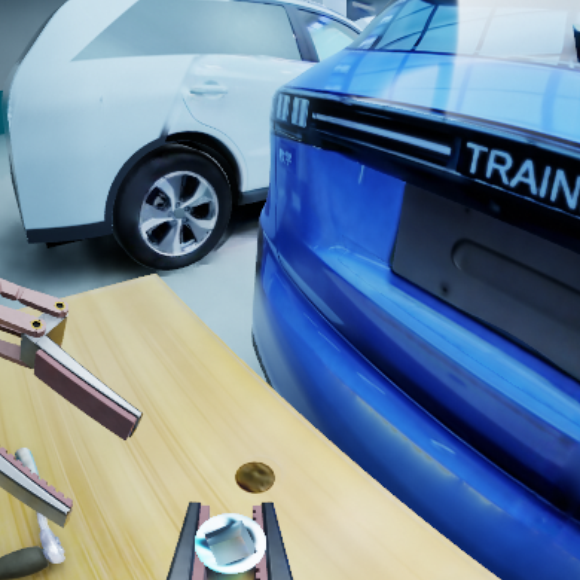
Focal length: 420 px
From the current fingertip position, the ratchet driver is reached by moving 204 mm to the left, 206 mm down and 132 mm forward.
